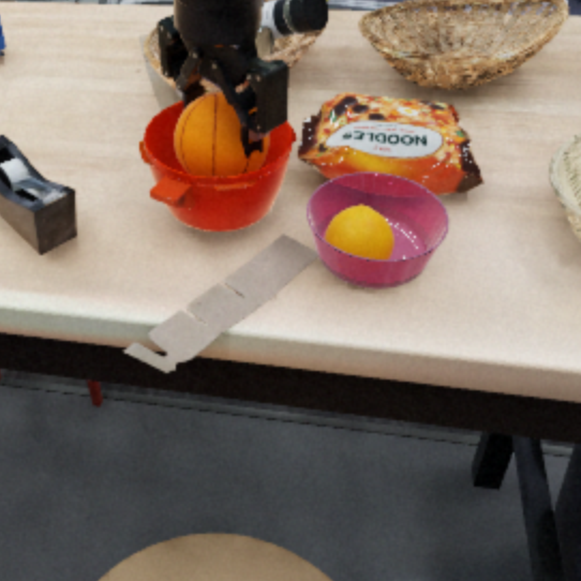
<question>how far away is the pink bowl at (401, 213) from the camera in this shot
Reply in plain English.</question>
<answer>I'd say 759 millimeters.</answer>
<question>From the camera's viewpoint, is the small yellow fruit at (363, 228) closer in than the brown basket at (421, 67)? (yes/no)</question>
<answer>Yes.</answer>
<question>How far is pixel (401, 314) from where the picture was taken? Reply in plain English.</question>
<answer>About 694 millimeters.</answer>
